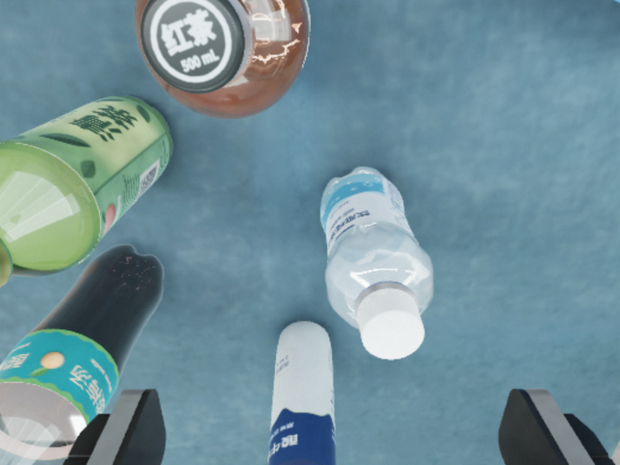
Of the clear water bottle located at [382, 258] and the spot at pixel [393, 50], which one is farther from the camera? spot at pixel [393, 50]
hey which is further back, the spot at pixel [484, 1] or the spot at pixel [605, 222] spot at pixel [605, 222]
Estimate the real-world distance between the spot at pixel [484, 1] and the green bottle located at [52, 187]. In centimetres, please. 28.1
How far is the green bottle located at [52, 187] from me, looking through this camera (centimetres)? 18.9
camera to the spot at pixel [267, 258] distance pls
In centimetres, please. 37.9
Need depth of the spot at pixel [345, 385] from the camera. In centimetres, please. 44.6
